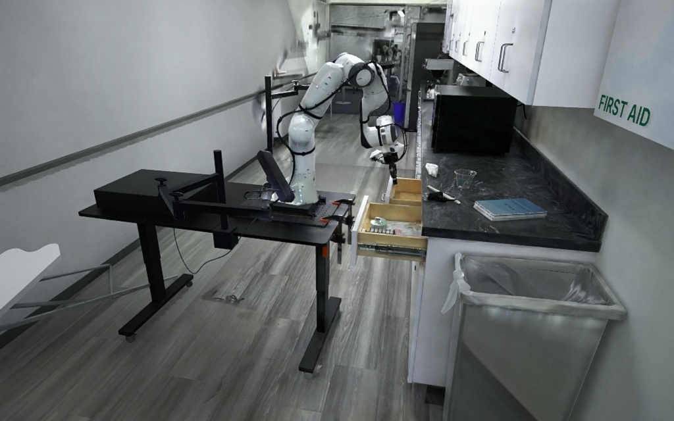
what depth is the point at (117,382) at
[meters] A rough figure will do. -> From the lens, the point at (117,382) is about 2.0 m away.
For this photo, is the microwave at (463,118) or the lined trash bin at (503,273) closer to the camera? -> When the microwave at (463,118) and the lined trash bin at (503,273) are compared by distance to the camera, the closer is the lined trash bin.
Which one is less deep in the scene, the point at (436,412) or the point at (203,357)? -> Weighing the point at (436,412) against the point at (203,357) for camera distance, the nearer is the point at (436,412).
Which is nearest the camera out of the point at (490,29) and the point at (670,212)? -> For the point at (490,29) versus the point at (670,212), closer to the camera is the point at (670,212).
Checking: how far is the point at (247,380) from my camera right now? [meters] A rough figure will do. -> Measured from the camera, the point at (247,380) is 2.0 m away.
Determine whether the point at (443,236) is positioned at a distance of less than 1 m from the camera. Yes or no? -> No
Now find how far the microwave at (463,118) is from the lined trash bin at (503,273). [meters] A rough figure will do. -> The distance from the lined trash bin at (503,273) to the microwave at (463,118) is 1.2 m.
